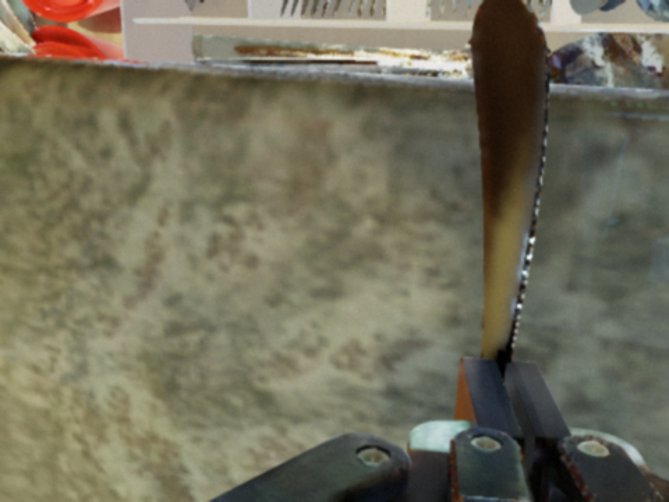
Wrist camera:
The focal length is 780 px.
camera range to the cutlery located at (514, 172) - 15.1 centimeters
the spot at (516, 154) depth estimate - 15.0 centimeters
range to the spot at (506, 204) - 15.5 centimeters
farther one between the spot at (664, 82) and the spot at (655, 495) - The spot at (664, 82)
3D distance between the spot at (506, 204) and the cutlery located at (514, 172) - 0.7 centimeters
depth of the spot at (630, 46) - 29.1 centimeters
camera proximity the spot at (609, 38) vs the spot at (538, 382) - The spot at (538, 382)
